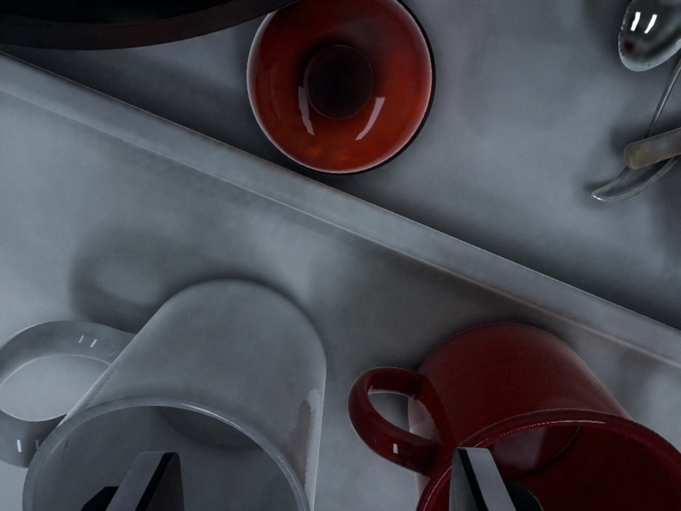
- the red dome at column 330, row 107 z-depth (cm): 18.6
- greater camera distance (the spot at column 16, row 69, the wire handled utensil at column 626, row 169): wire handled utensil at column 626, row 169
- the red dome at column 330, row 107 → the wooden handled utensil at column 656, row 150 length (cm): 12.7
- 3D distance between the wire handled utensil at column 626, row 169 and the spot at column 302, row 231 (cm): 13.2
